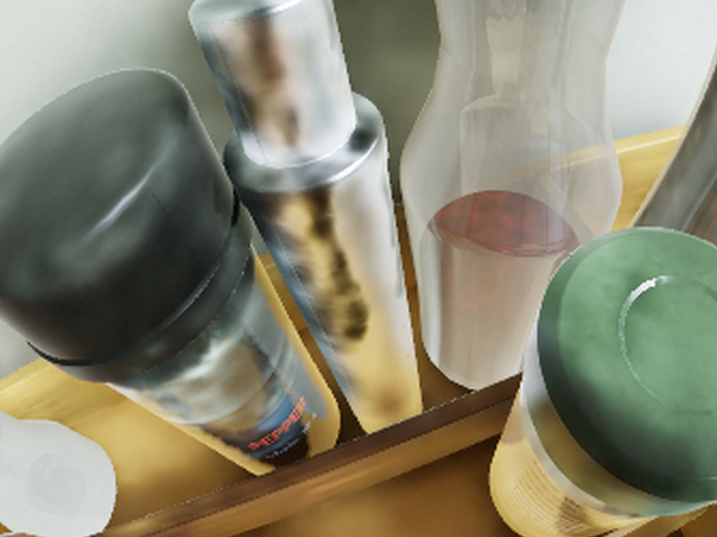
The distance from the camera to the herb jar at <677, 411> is 57mm.
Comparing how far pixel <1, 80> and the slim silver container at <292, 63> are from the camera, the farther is pixel <1, 80>.
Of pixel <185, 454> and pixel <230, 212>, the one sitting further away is pixel <185, 454>.
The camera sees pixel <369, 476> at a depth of 147mm.
